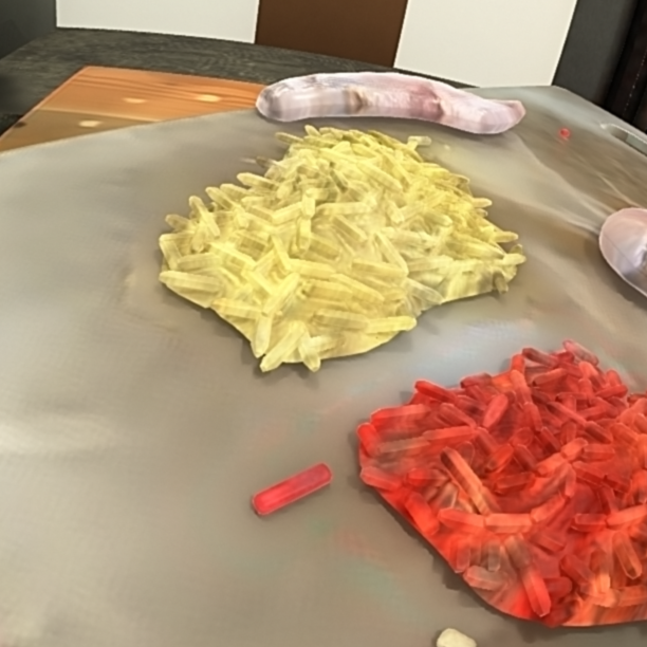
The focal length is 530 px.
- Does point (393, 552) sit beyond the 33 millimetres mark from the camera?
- Yep.
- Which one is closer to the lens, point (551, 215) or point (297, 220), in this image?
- Point (297, 220).
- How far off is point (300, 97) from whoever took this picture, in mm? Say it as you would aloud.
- One hundred eighty-two millimetres.
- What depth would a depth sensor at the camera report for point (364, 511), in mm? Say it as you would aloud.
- Eighty-five millimetres.
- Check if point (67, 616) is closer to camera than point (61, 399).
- Yep.
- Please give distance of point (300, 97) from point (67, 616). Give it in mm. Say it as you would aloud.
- One hundred seventy-six millimetres.
